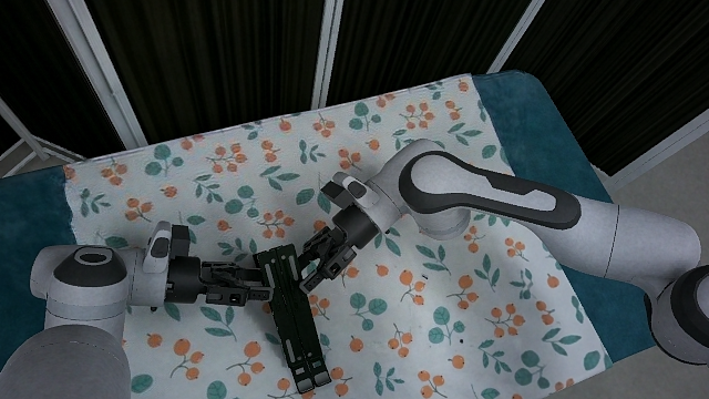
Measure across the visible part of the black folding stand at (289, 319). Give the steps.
Real size: about 6.5 cm
Edge pixels: (275, 324), (312, 313)
Size in the image = sqrt((312 - 275)^2 + (324 - 313)^2) = 39 px
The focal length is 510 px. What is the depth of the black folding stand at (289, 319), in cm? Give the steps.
Distance = focal length * real size / size in the image = 510 * 6.5 / 39 = 85.0 cm
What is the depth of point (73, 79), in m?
1.140
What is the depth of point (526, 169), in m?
1.152
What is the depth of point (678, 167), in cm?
214.6
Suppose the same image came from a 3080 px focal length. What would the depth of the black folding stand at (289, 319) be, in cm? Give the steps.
Distance = focal length * real size / size in the image = 3080 * 6.5 / 39 = 513.3 cm
